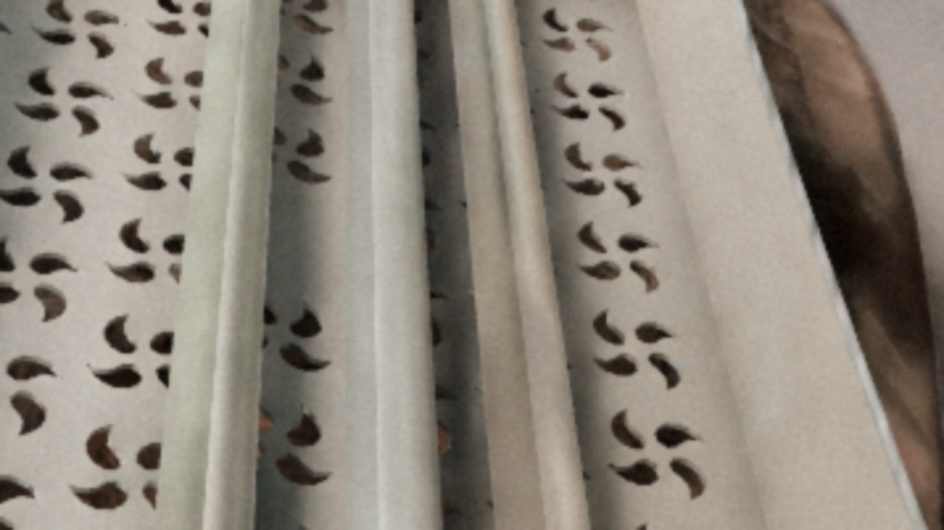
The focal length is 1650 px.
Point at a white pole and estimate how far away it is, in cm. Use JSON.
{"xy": [528, 470], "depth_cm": 27.7}
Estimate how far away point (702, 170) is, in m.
0.366
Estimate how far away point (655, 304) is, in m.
0.344
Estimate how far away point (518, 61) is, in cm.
37.4
